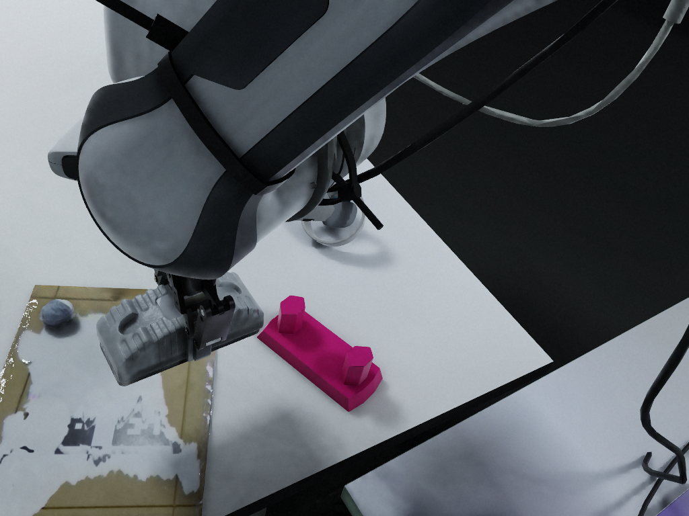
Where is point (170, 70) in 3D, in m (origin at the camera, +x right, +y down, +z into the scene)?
(-0.065, -0.071, 0.226)

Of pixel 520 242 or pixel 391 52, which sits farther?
pixel 520 242

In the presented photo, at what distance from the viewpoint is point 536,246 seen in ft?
6.92

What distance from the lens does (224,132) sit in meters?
0.23

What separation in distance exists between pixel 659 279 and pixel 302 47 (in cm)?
220.5

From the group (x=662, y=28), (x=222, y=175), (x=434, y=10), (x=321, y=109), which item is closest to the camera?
(x=434, y=10)

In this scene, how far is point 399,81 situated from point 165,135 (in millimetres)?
99

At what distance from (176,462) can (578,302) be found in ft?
5.39

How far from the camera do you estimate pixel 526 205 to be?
2282 mm

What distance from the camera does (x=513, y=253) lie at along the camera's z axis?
2059 mm

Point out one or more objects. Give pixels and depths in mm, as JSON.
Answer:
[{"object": "magenta marker holder", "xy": [311, 348], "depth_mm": 677}, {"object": "grey whiteboard eraser", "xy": [152, 338], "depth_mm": 507}]

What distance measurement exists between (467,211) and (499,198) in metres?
0.18

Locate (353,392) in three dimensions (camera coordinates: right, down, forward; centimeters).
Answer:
(1.0, 14.5, 64.4)

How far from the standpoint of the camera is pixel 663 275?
83.17 inches

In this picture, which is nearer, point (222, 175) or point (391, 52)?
point (391, 52)

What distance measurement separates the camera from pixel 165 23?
23.7 cm

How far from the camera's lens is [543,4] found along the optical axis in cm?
19.4

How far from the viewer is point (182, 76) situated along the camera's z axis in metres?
0.23
